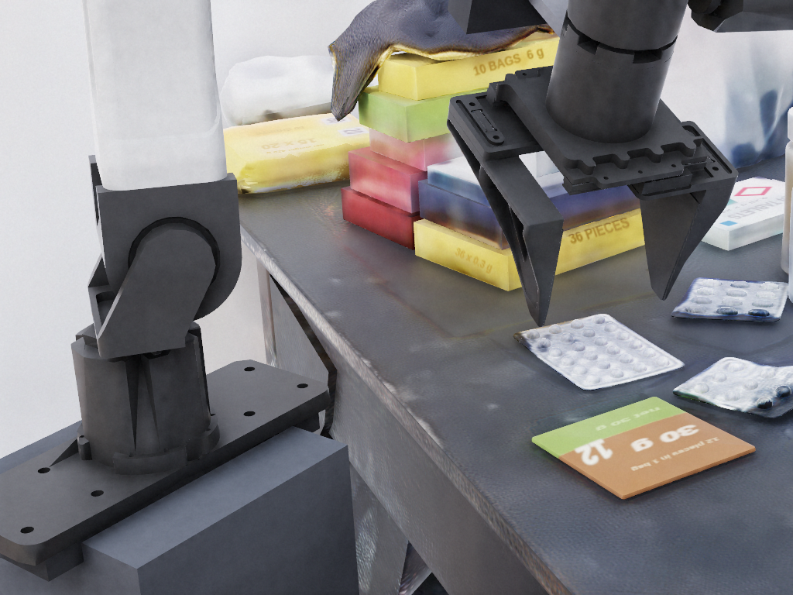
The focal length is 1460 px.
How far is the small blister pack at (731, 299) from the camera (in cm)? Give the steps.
True size: about 6.0 cm
Opposite edges: (683, 297), (785, 302)
Size in the image = sqrt((785 - 683)^2 + (302 - 297)^2) = 102 px
Distance = focal length * true size / size in the image = 1460 * 6.0 / 102 = 85.9 cm
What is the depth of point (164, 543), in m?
0.656
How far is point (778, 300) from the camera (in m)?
0.867
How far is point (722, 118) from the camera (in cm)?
110.0
